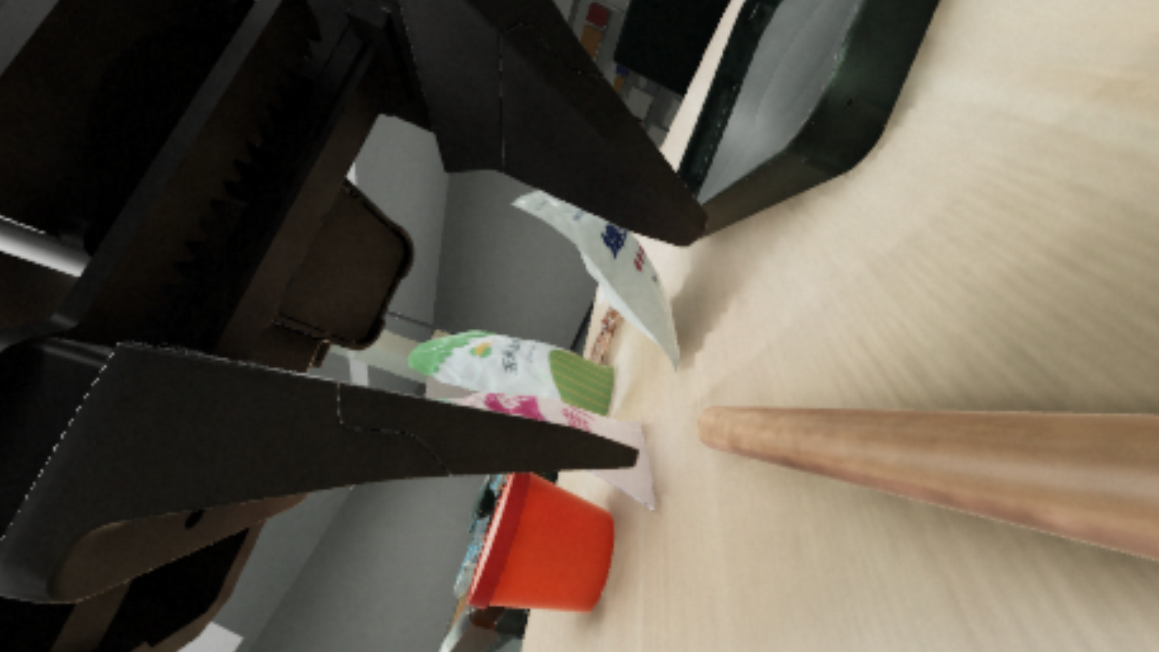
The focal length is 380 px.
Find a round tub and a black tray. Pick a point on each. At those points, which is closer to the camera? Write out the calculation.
Round tub: at (541, 569), depth ≈ 29.8 cm
Black tray: at (858, 13), depth ≈ 17.5 cm
Depths: 17.5 < 29.8
Answer: black tray
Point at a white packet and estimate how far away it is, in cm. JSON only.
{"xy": [630, 267], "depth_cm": 30.5}
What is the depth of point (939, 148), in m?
0.15
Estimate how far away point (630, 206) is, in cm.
8.7
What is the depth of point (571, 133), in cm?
7.5
